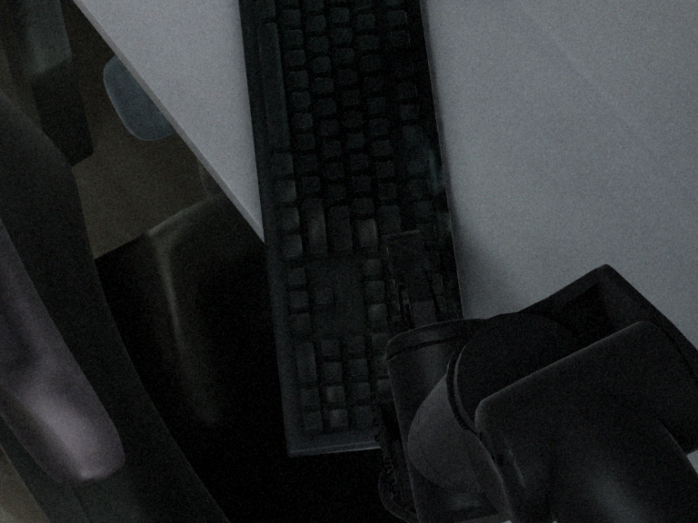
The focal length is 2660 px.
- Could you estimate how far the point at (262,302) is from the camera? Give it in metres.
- 2.39 m.
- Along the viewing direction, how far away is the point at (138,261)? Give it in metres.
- 2.40 m.
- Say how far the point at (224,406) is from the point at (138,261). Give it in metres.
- 0.16 m.
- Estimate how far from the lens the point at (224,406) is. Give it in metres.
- 2.34 m.
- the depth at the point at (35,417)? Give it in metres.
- 1.67 m.
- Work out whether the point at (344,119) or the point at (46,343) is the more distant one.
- The point at (344,119).
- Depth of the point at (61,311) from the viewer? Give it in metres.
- 2.00 m.
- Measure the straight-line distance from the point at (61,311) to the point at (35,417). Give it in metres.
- 0.33 m.
